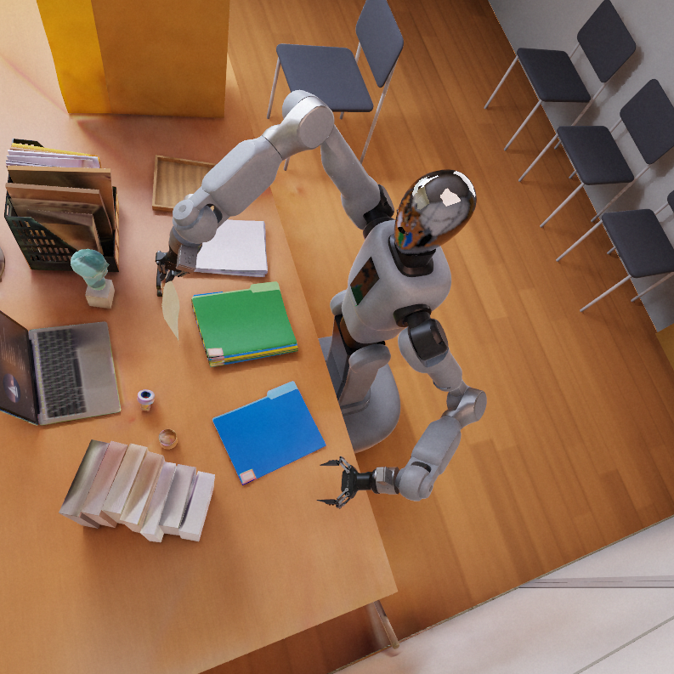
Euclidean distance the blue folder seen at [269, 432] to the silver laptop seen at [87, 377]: 0.57m
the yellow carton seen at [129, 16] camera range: 1.79m
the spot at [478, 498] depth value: 2.56m
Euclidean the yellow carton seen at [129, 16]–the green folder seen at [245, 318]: 1.01m
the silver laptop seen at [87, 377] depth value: 1.64m
